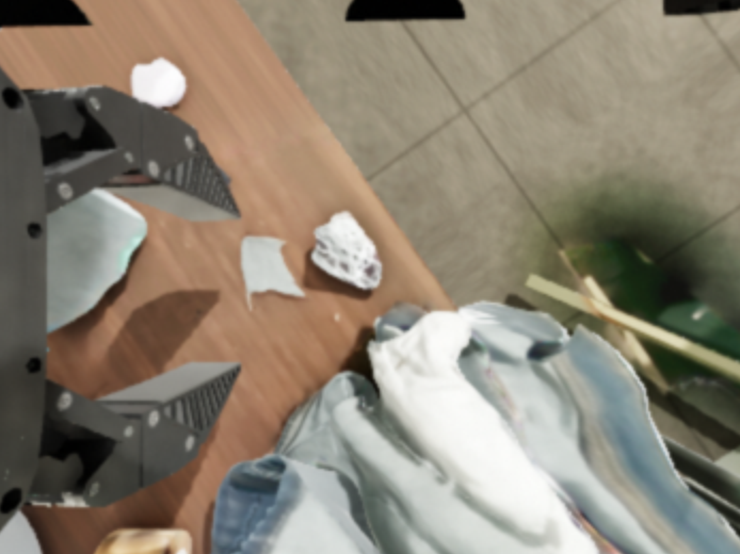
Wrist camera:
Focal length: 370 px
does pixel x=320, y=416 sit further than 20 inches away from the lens No.
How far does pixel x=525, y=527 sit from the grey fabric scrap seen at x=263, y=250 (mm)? A straight line from the grey fabric scrap seen at x=263, y=250 to pixel x=525, y=527 would be 199 millimetres long.
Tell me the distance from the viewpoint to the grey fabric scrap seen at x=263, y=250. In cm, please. The z-distance from the camera to the grey fabric scrap seen at x=263, y=250 is 23.7 centimetres.
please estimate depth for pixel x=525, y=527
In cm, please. From the lens, pixel x=525, y=527 is about 15.0 centimetres away.
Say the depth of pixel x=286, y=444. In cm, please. From where the picture was taken, pixel x=286, y=444 is about 22.1 centimetres away.
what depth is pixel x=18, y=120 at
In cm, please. From where the picture was taken, pixel x=18, y=120 is about 6.4 centimetres away.
